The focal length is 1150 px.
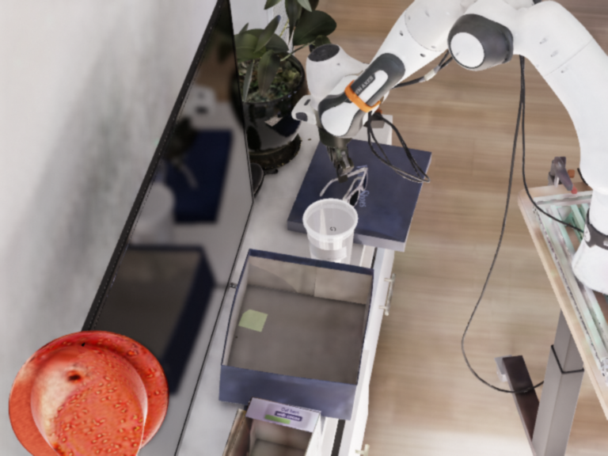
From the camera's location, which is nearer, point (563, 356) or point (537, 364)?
point (563, 356)

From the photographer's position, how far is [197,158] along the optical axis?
6.974 feet

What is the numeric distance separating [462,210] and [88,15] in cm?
167.3

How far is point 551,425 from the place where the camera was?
8.617 feet

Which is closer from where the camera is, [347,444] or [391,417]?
[347,444]

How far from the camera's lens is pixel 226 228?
2.402m

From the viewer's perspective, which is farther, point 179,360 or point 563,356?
point 563,356

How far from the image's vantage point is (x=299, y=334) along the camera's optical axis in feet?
7.874

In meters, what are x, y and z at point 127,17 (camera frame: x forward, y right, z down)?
(2.399, -0.369, -0.440)

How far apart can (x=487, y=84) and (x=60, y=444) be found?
2.672 m

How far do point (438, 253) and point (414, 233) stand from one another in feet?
0.346

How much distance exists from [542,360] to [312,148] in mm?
885

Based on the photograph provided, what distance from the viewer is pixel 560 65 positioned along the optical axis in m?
2.005

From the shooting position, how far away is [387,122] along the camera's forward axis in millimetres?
2497

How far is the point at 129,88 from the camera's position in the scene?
2.464m

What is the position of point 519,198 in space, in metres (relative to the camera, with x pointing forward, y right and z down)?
(2.540, 0.477, -0.066)

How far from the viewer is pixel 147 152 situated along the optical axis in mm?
2657
